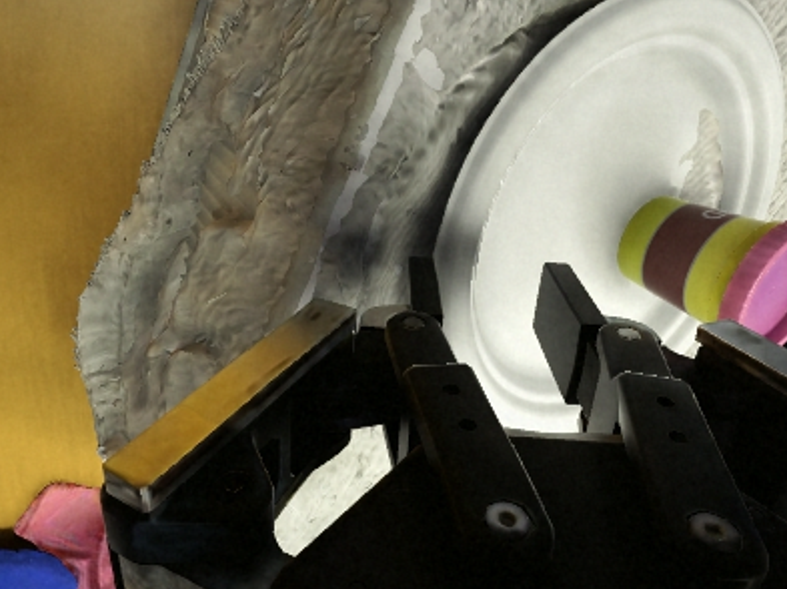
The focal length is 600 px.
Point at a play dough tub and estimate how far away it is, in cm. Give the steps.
Position in the image: (669, 251)
Endpoints: (659, 298), (713, 208)
Apparent span = √((713 − 659)² + (298 − 208)²) = 105 px
Real span ≈ 3.8 cm
Depth = focal length × real span / apparent span = 600 × 3.8 / 105 = 21.7 cm
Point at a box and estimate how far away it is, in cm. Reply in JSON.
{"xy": [367, 107], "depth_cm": 16.0}
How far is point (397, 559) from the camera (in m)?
0.077
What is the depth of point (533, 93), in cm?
16.9
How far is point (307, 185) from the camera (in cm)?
17.1
